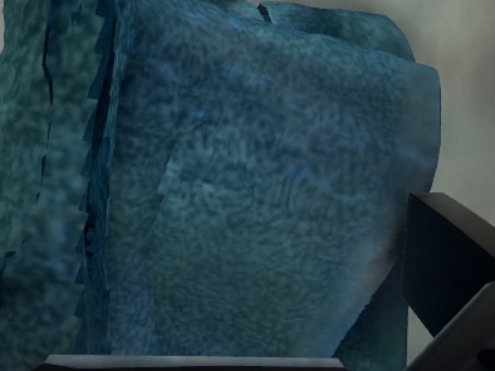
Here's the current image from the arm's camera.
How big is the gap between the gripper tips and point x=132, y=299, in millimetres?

approx. 28mm

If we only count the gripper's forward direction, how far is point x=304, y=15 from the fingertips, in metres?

approx. 0.047m

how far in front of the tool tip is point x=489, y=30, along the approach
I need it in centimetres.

approx. 5.8cm

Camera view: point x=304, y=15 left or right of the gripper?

right

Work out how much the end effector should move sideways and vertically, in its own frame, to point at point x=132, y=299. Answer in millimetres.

left 12mm, down 24mm

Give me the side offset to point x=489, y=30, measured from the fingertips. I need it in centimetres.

right 8.8cm

